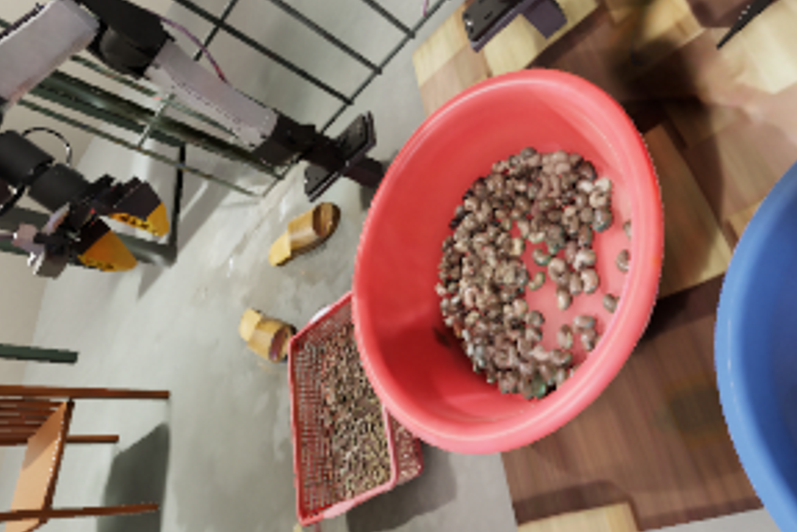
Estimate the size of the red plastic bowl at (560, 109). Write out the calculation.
Real span ≈ 43.4 cm
Edge pixels: (421, 440), (597, 87)
Span in the image = √((597 - 421)² + (440 - 87)²) = 394 px
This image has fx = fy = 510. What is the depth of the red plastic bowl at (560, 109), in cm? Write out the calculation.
Distance from the camera = focal length × real span / span in the image = 510 × 43.4 / 394 = 56.2 cm
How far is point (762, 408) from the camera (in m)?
0.374
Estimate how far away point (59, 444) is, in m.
1.322
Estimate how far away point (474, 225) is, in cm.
78.9
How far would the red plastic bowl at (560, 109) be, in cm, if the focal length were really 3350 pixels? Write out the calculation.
Distance from the camera = focal length × real span / span in the image = 3350 × 43.4 / 394 = 369.0 cm
